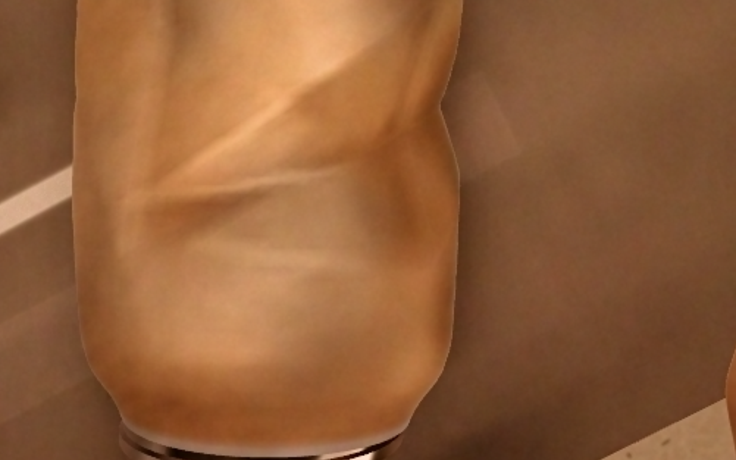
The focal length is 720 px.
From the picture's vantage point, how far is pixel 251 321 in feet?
0.34

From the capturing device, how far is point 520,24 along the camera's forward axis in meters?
0.17

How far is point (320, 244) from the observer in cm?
10.7

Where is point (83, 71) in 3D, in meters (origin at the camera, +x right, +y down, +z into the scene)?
(-0.048, -0.026, 0.119)

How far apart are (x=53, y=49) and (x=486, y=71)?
0.10m

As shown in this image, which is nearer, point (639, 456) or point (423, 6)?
point (423, 6)

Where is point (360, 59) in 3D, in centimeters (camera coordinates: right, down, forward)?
(-0.1, -2.5, 10.8)

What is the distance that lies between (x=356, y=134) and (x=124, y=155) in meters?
0.04

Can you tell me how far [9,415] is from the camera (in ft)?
0.55

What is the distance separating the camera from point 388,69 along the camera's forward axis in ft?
0.37

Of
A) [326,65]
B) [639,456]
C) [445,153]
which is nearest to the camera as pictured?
[326,65]

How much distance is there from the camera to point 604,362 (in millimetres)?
173

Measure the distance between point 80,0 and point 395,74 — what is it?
0.06m

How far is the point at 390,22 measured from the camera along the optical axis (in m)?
0.11

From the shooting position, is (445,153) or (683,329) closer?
(445,153)

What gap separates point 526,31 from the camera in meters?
0.17
